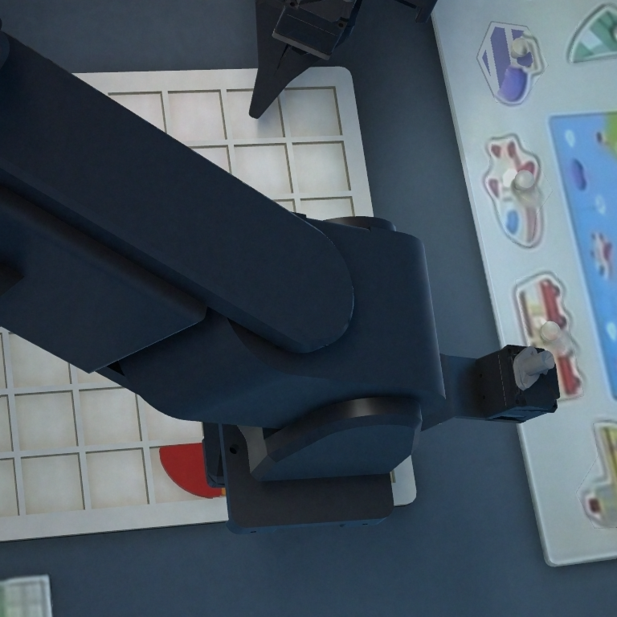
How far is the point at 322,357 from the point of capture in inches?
24.72

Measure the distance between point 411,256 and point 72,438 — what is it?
0.818 feet

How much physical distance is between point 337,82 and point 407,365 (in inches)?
12.68

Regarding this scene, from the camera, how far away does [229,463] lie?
74.1 cm

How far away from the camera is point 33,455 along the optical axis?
85.3 cm

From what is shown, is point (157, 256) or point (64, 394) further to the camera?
point (64, 394)

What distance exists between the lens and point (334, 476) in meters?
0.73

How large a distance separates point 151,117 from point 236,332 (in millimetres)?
333

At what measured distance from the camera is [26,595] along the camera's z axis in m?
0.84

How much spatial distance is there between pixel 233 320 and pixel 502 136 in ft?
1.27

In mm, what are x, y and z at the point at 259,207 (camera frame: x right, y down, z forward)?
(-16, -32, 612)

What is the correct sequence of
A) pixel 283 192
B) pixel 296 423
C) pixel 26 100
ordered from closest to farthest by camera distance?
pixel 26 100 → pixel 296 423 → pixel 283 192

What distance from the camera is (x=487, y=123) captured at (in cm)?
95.9

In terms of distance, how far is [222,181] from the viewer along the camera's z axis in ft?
1.99

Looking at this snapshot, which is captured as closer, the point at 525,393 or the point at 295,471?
the point at 295,471

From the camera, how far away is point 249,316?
0.60m

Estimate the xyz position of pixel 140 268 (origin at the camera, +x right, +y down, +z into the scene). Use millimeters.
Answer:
(-51, -12, 585)

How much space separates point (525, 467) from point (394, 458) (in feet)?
0.71

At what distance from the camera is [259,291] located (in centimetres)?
60.2

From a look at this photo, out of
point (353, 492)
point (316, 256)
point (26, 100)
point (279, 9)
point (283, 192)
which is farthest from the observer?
point (283, 192)

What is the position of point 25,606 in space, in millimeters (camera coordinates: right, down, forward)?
(-122, 129, 835)

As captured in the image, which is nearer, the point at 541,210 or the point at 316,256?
the point at 316,256

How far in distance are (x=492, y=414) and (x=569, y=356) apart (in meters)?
0.17
